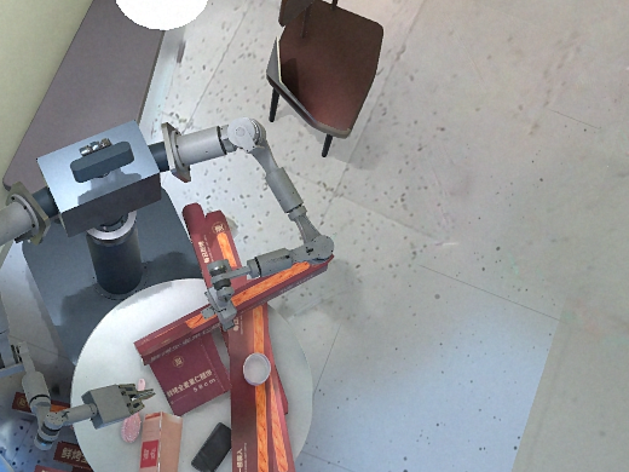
Query: How far does the camera sit from the long maroon packaging at x=282, y=445? Reply in plain English.
Result: 11.1 feet from the camera.
Query: How far does the camera sit from the chair at x=315, y=58? Reply in plain English.
Result: 13.6 feet from the camera.
Query: How far does the camera sit from the surface at x=255, y=419? Reply in plain English.
Result: 11.1 feet from the camera.
Query: How far does the camera sit from the white paper cup at x=259, y=369? Reply in plain English.
Result: 11.2 feet from the camera.
